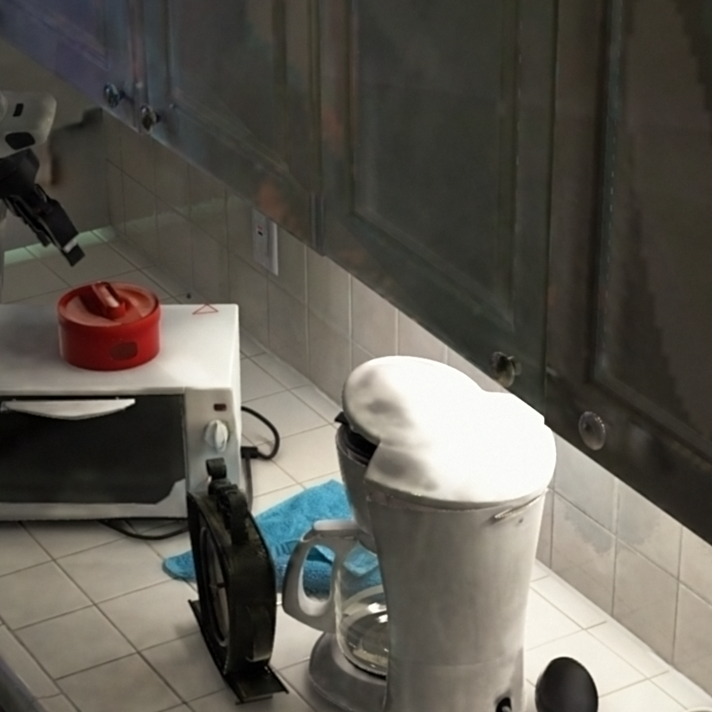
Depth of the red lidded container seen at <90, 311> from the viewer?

2.70 metres

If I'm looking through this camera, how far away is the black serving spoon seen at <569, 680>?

2.43 metres

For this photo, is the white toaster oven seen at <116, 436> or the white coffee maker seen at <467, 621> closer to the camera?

the white coffee maker

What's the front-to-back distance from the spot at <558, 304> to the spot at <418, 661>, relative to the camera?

0.38 metres

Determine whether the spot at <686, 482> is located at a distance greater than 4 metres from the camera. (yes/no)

no

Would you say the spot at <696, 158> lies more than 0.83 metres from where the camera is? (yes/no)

yes

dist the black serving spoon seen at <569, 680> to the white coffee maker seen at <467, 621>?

0.21 metres

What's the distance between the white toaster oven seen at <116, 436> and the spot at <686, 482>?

1.01 metres

